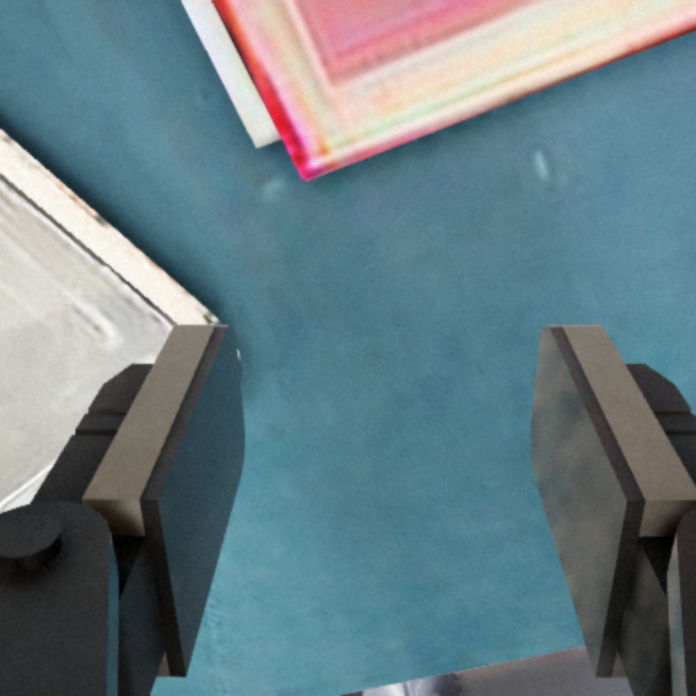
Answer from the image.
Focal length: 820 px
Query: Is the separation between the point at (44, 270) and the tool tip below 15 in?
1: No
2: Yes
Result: 2: Yes
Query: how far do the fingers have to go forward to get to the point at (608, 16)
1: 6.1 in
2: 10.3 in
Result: 1: 6.1 in
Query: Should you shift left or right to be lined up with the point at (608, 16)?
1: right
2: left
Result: 1: right
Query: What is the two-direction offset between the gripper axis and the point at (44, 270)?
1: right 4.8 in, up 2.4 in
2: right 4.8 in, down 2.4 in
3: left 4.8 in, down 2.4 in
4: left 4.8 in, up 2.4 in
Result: 3: left 4.8 in, down 2.4 in
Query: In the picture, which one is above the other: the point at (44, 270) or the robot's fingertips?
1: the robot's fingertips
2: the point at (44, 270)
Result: 2: the point at (44, 270)
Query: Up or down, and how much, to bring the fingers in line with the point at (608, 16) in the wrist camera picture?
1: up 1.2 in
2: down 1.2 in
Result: 1: up 1.2 in
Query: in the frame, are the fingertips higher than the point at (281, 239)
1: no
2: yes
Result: 1: no
